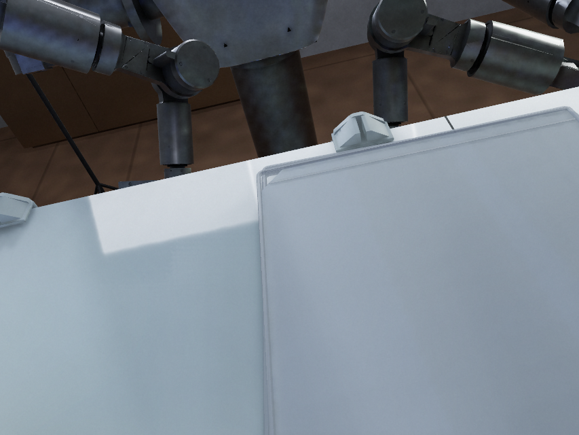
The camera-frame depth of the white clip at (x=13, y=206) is 512 millimeters.
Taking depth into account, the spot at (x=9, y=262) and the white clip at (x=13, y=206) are 74 millimeters apart.
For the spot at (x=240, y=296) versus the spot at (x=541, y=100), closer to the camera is the spot at (x=240, y=296).
